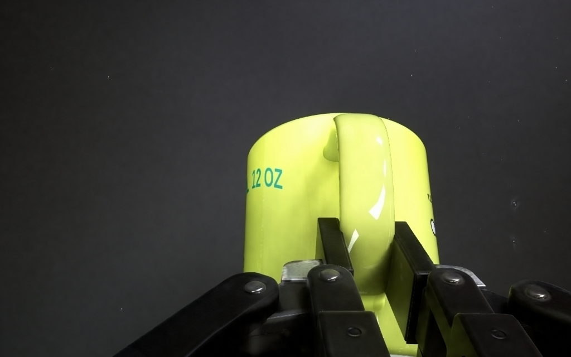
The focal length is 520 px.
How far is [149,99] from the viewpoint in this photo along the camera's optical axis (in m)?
0.394

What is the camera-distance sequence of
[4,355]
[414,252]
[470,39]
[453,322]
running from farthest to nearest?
[470,39]
[4,355]
[414,252]
[453,322]

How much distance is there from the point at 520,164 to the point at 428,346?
31.0cm

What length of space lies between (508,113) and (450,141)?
0.052 m

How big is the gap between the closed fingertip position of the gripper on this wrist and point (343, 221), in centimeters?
1.9

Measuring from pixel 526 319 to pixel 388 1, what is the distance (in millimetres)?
339

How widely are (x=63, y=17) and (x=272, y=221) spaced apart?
0.291 m

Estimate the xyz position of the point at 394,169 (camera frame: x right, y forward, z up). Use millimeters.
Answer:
(44, 208, 4)

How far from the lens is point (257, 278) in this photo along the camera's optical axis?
12.4 centimetres

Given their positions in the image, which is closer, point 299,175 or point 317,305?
point 317,305

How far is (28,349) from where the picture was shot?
368mm

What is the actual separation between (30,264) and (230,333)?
32.2 centimetres

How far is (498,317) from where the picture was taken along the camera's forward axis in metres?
0.103

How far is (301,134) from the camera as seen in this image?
0.704ft

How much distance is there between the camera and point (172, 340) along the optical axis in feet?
0.326

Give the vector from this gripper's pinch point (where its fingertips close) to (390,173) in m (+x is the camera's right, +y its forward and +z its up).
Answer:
(0.008, -0.010, 0.025)

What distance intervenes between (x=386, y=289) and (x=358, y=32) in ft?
0.937

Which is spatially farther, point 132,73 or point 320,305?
point 132,73

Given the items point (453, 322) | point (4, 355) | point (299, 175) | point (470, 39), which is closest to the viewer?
point (453, 322)

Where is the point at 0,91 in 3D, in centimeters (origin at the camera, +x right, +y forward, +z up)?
(-21.4, 39.0, 6.6)

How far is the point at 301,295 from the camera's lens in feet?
0.419

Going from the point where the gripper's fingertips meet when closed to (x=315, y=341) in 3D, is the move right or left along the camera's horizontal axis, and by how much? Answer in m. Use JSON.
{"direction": "left", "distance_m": 0.018}

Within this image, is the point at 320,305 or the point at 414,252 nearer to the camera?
the point at 320,305

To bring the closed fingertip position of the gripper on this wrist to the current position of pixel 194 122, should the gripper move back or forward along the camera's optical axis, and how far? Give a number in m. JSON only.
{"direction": "forward", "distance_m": 0.220}

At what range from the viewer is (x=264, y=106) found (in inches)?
15.60

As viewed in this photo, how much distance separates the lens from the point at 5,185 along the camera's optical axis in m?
0.382

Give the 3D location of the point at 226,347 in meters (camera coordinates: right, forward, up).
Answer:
(-0.012, 0.106, -0.034)
